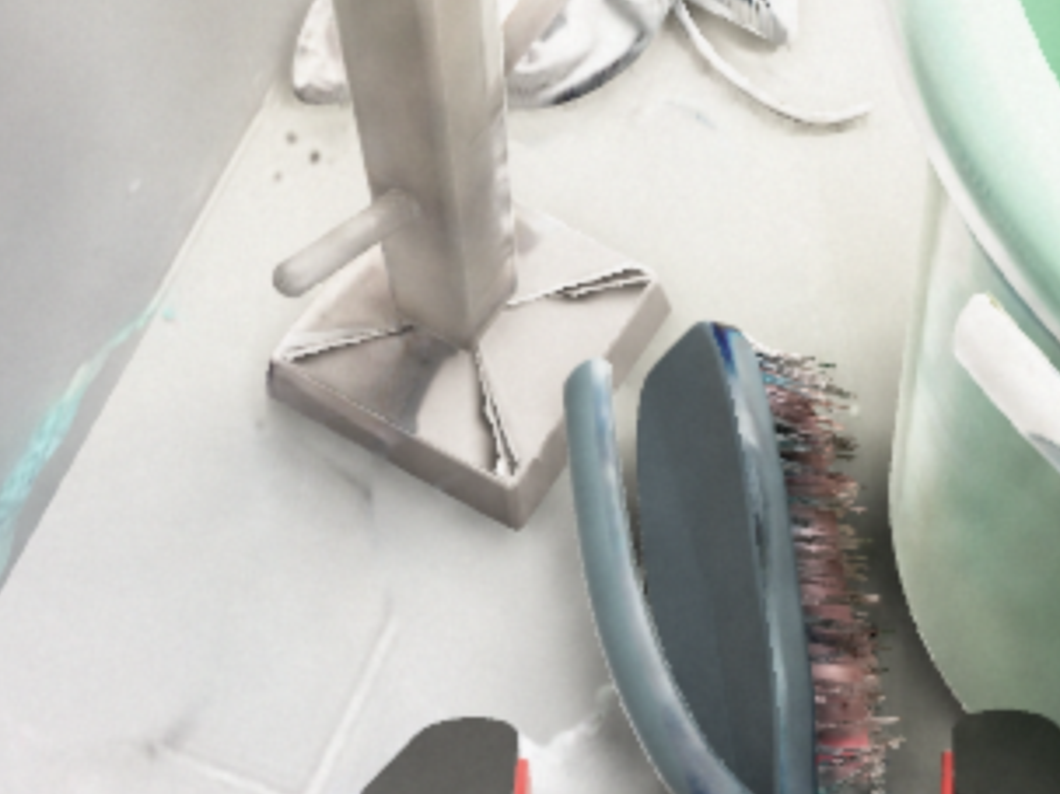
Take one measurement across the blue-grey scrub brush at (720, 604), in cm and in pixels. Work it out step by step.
Physical size ≈ 8.2 cm
Opposite edges: (594, 628), (864, 577)
Size in pixels = √((864 − 594)² + (628 − 577)²) = 275 px
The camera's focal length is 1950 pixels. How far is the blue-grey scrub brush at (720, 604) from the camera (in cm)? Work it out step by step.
Depth = focal length × physical size ÷ size in pixels = 1950 × 8.2 ÷ 275 = 58.1 cm
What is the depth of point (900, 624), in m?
0.599
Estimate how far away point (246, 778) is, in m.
0.572
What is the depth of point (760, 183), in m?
0.657
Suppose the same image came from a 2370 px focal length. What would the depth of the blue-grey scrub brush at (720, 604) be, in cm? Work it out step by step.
Depth = focal length × physical size ÷ size in pixels = 2370 × 8.2 ÷ 275 = 70.7 cm
